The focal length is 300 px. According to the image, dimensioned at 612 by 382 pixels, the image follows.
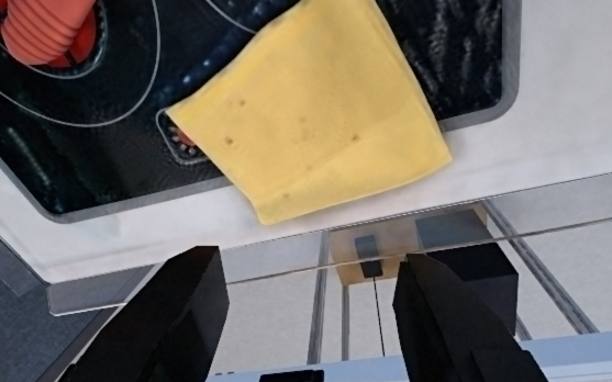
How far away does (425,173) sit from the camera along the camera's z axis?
0.157 meters

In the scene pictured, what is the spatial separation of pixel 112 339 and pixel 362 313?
1.237 meters

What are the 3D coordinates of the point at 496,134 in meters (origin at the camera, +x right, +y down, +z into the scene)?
(0.095, -0.028, 0.149)

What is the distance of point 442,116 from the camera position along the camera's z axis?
145 millimetres

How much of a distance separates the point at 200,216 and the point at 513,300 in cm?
69.9

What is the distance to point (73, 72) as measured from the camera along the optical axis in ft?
0.513

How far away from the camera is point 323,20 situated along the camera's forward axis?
127 mm

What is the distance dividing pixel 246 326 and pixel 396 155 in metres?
1.323

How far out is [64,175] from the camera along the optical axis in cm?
18.5

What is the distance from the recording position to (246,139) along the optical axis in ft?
0.512

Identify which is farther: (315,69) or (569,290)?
(569,290)

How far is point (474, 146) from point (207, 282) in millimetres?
142

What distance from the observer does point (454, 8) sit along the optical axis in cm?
12.5

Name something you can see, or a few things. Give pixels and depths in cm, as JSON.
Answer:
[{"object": "yellow cloth", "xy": [353, 81], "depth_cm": 13.6}]

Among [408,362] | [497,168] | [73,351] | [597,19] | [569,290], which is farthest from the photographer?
[569,290]

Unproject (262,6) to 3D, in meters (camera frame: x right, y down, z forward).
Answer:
(-0.018, -0.076, 0.134)

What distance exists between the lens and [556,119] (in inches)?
5.61

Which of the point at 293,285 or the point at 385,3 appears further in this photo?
the point at 293,285
